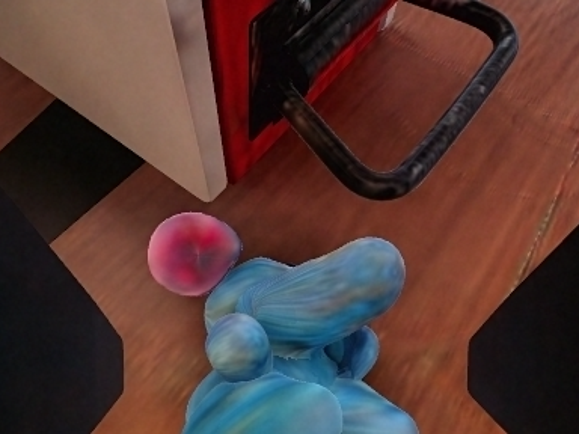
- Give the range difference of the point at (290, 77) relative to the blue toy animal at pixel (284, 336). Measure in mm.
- It's 32 mm farther away.
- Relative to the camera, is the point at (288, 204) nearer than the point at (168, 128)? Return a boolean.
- false
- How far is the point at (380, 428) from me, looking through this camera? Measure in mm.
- Looks like 95 mm.
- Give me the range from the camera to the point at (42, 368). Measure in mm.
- That's 60 mm.
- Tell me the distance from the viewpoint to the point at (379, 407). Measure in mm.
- Roughly 99 mm.
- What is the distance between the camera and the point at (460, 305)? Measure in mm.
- It's about 143 mm away.
